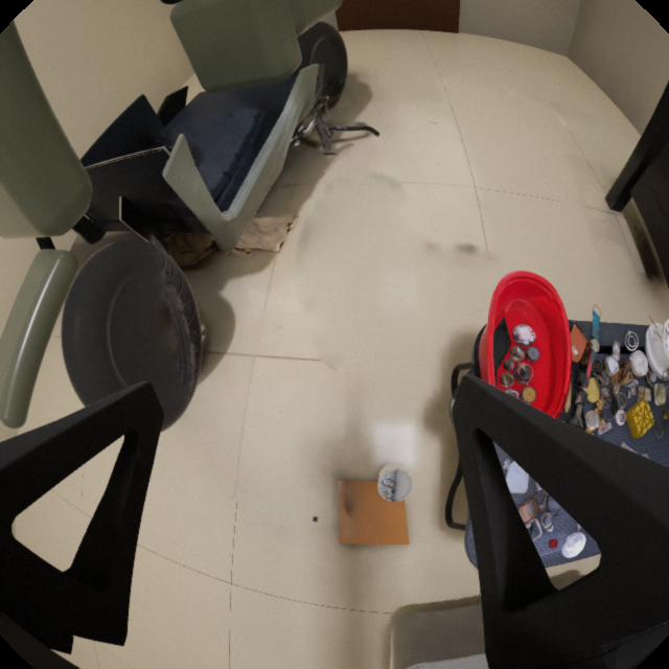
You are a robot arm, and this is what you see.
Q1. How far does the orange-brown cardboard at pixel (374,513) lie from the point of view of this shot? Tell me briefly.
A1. The orange-brown cardboard at pixel (374,513) sits about 584 mm away.

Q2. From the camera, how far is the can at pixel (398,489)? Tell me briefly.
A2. Maybe 493 mm.

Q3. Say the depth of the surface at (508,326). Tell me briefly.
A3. It's about 411 mm away.

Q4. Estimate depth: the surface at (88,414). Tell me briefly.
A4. Looks like 53 mm.

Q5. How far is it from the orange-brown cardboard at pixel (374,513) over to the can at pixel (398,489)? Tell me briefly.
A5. roughly 145 mm

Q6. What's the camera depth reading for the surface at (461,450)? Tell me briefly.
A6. Looks like 76 mm.

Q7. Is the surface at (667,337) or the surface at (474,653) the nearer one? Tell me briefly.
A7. The surface at (474,653), I think.

